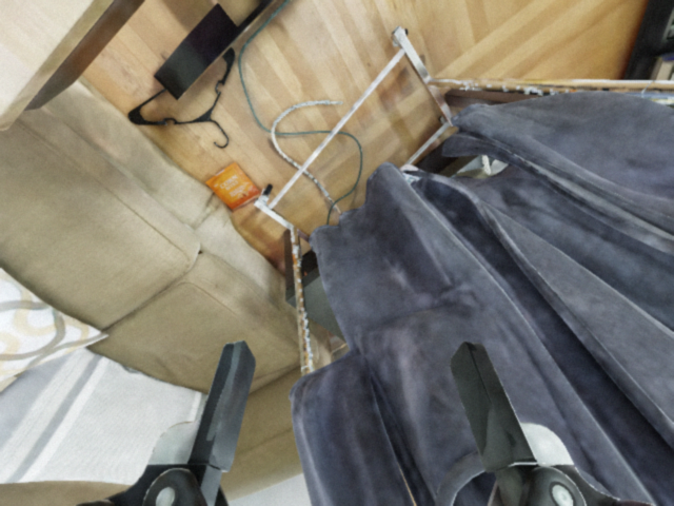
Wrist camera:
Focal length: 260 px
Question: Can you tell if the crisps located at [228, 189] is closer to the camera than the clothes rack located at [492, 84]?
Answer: nope

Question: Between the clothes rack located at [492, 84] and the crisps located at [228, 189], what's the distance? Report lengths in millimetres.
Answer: approximately 894 mm

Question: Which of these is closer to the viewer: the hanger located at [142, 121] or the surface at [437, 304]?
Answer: the surface at [437, 304]

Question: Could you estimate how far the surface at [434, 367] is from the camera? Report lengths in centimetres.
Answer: approximately 18.2 cm

